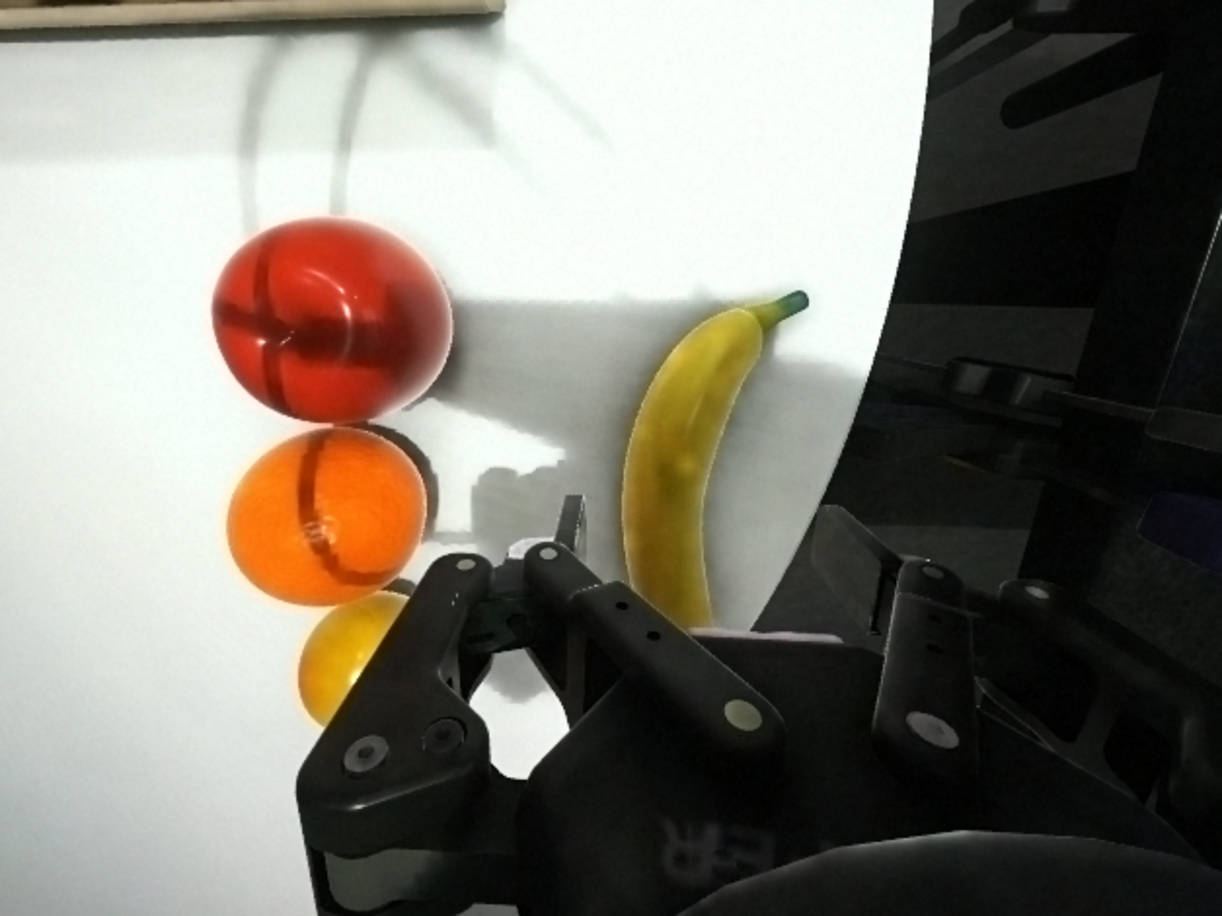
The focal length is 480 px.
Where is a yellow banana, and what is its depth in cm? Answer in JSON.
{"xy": [714, 382], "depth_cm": 17.9}
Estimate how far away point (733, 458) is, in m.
0.22
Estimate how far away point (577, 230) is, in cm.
19.9
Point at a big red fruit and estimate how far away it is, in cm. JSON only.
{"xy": [367, 316], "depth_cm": 15.1}
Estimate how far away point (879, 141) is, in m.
0.19
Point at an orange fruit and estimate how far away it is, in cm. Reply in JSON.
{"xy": [295, 544], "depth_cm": 16.2}
